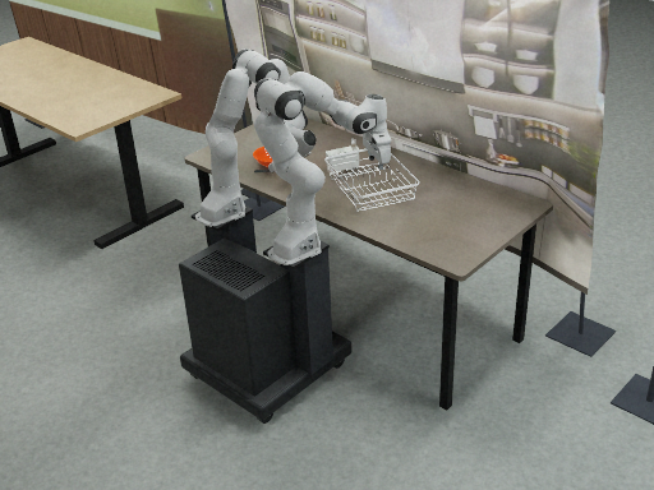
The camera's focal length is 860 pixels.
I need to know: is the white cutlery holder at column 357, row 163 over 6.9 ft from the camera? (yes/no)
yes
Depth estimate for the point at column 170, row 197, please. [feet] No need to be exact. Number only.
18
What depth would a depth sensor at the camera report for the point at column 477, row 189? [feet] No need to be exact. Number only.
12
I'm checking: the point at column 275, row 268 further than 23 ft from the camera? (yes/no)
no
